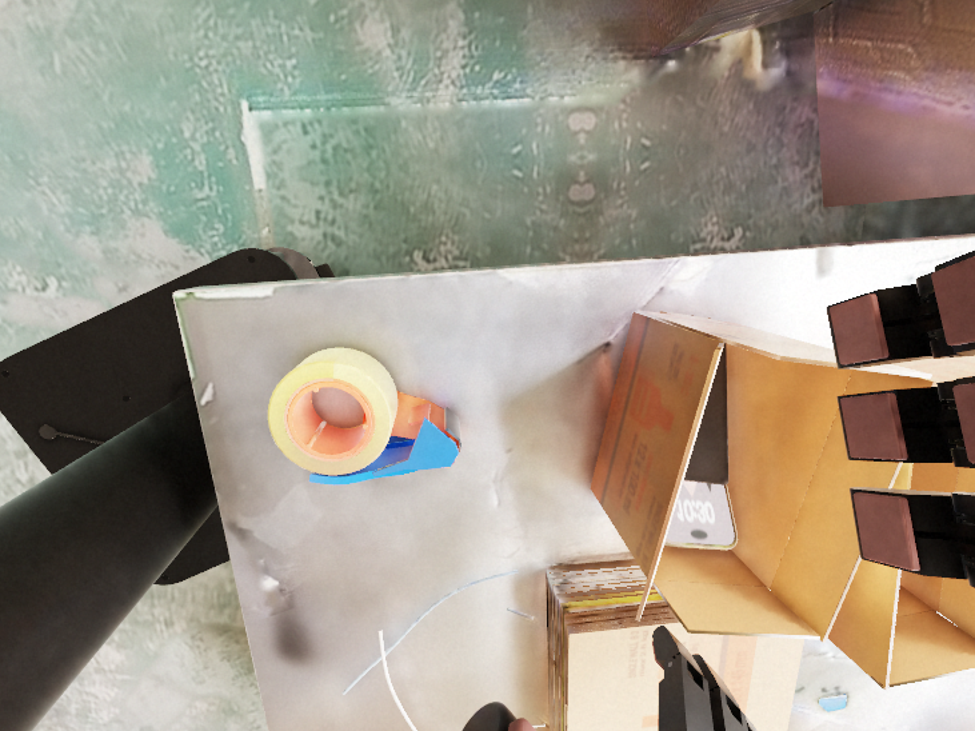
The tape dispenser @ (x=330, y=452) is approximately 6.1 inches in width.
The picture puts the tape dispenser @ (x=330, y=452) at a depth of 16.5 inches.
